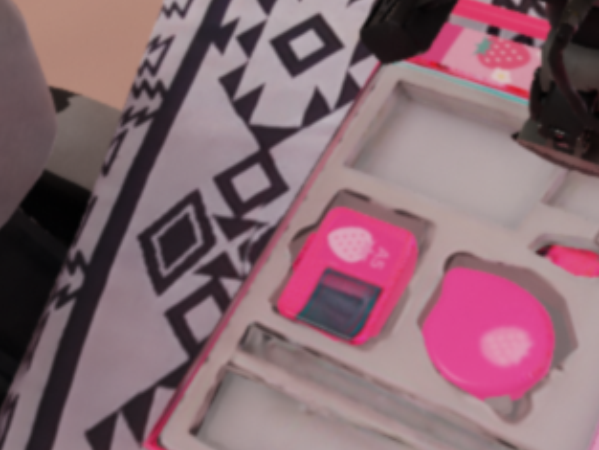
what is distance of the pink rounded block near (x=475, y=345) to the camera It's 51.0 cm away.
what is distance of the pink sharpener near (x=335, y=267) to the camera It's 55.1 cm away.
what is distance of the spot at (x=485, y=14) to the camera It's 69.1 cm away.
